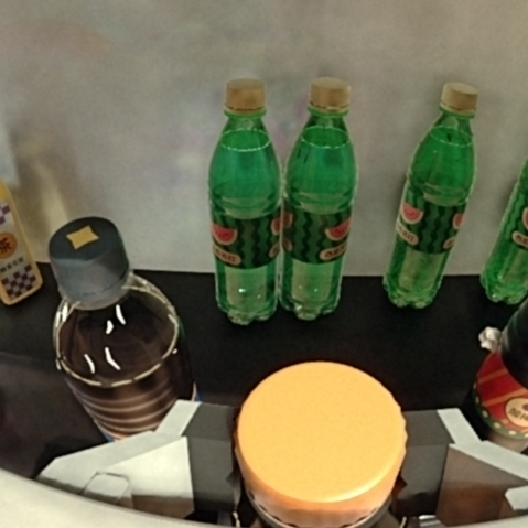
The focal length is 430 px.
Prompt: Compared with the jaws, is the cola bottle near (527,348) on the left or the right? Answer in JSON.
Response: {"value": "right"}

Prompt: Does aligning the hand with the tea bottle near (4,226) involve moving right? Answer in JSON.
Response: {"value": false}

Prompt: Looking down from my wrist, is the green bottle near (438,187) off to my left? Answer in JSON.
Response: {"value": false}

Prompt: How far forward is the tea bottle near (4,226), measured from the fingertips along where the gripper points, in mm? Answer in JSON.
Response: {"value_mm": 257}

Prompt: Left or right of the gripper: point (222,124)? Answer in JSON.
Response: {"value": "left"}

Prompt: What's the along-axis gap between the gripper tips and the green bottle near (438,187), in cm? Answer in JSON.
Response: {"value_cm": 26.8}

